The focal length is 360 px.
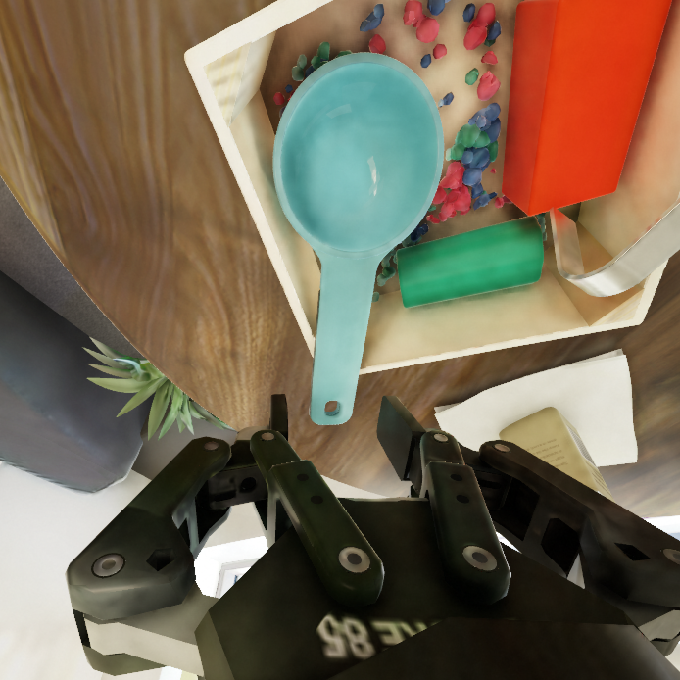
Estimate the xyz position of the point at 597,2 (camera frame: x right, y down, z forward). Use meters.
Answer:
(0.067, -0.088, 0.126)

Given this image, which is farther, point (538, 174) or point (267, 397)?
point (267, 397)

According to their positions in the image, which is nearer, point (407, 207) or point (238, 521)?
point (407, 207)

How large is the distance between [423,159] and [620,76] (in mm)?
57

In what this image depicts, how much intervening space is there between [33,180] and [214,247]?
93mm

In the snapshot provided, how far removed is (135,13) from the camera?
0.484ft

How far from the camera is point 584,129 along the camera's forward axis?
0.145 m

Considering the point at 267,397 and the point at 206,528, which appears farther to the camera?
the point at 267,397

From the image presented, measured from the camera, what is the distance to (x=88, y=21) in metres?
0.147

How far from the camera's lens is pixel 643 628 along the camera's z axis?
7.6cm

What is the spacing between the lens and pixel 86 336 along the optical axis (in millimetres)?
1065

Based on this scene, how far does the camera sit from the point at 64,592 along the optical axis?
0.896 m

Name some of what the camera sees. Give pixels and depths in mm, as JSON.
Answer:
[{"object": "teal scoop", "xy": [347, 115], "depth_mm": 163}, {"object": "napkins", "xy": [588, 400], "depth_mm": 274}, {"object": "gravel", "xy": [485, 150], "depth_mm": 175}, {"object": "potted plant", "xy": [130, 365], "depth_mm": 764}]

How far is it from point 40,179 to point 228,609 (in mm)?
221

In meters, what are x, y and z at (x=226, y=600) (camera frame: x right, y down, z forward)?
(-0.022, 0.050, 0.059)

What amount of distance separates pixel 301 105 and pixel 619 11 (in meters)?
0.091

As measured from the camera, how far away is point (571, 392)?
0.887 feet

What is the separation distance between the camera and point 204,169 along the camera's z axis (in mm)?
181
